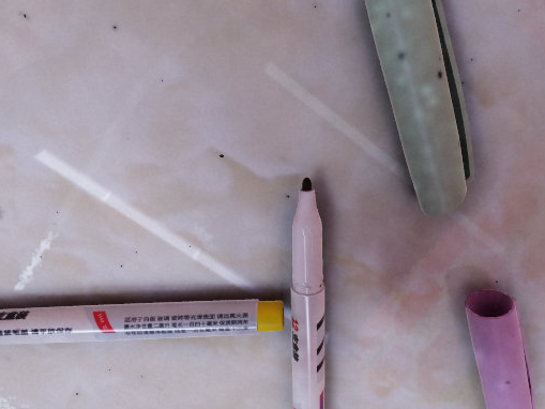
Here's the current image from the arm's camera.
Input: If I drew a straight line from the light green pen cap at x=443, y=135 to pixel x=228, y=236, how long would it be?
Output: 6.4 cm
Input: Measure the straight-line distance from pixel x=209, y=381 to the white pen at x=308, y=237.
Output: 6.8 cm
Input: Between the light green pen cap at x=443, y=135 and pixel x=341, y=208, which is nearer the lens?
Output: the light green pen cap at x=443, y=135
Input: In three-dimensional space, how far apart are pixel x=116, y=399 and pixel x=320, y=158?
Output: 11.1 cm
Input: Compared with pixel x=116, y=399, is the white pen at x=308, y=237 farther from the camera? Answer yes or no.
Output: no
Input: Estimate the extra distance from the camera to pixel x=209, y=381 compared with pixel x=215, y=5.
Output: 4.1 cm
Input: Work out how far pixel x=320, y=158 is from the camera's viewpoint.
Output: 9.8 cm
